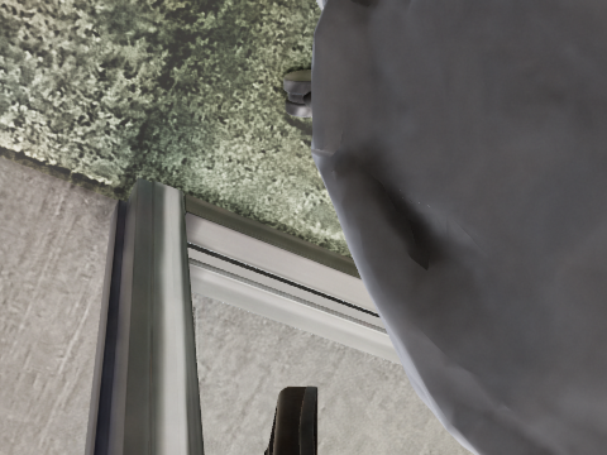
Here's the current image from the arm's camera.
**Question:** How far is pixel (x=591, y=41) from where the picture was taken?
**Answer:** About 18 centimetres

**Question:** Give me the range from the camera to pixel (x=315, y=60).
**Answer:** About 28 centimetres

**Question:** Find the real distance, not the image one, between pixel (x=315, y=60) and pixel (x=477, y=70).
**Answer:** About 8 centimetres

